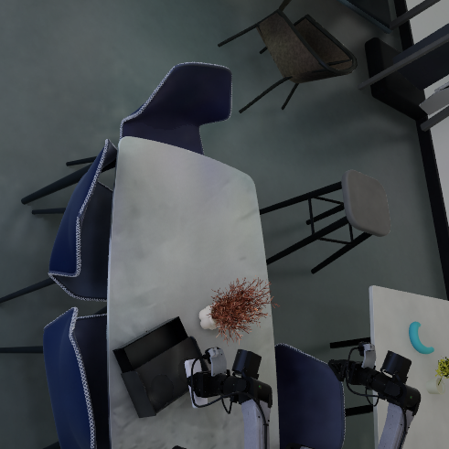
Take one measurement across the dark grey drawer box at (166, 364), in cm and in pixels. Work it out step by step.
Actual span ~ 25.9 cm
Endpoints: (124, 382), (200, 350)
Apparent span = sqrt((200 - 124)**2 + (382 - 350)**2) = 82 px
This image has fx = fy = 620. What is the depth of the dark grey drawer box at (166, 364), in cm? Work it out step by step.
Distance = focal length * actual span / apparent span = 620 * 25.9 / 82 = 195.8 cm
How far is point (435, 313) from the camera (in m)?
2.955
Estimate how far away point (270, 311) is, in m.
2.287
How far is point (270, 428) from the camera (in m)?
2.094
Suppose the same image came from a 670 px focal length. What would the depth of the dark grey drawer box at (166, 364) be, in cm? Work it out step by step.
Distance = focal length * actual span / apparent span = 670 * 25.9 / 82 = 211.6 cm
